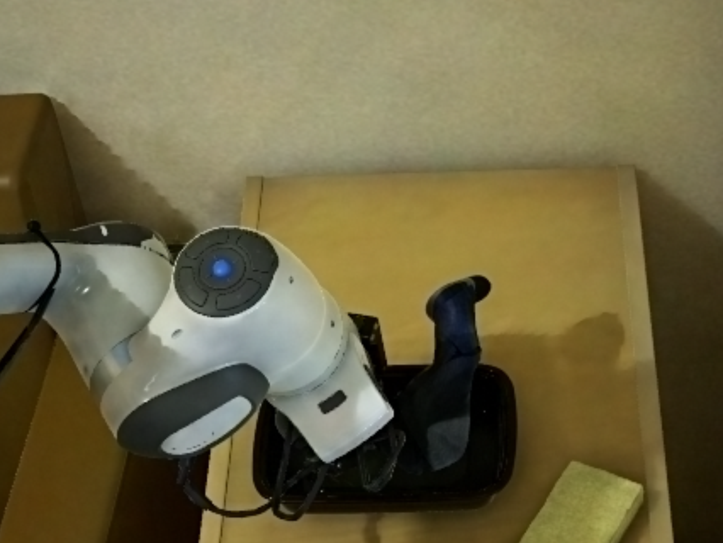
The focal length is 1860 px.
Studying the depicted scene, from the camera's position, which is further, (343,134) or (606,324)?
(343,134)

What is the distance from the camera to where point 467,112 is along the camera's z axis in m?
1.819

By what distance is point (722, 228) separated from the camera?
1.893m

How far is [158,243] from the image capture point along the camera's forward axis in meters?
1.353

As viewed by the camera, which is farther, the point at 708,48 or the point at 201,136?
the point at 201,136

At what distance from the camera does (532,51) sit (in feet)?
5.776

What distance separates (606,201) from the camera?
5.953ft

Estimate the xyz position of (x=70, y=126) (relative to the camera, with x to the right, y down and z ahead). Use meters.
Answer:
(-0.294, -0.147, 1.877)

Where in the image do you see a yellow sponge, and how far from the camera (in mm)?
(579, 508), 1516 mm

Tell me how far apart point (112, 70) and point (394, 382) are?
0.445 meters

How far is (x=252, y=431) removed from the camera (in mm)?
1651

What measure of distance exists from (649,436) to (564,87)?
0.378 meters

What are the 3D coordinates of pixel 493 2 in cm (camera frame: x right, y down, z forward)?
(12.2, -25.0, 172.5)

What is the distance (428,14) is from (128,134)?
34.4 centimetres

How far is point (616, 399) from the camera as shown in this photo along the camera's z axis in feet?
5.340

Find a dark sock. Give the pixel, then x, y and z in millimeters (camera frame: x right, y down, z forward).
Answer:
(423, 423), at (51, 125, 1528)

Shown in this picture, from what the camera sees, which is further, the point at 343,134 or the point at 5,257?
the point at 343,134

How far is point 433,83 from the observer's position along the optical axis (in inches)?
70.78

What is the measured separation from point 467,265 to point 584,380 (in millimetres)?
188
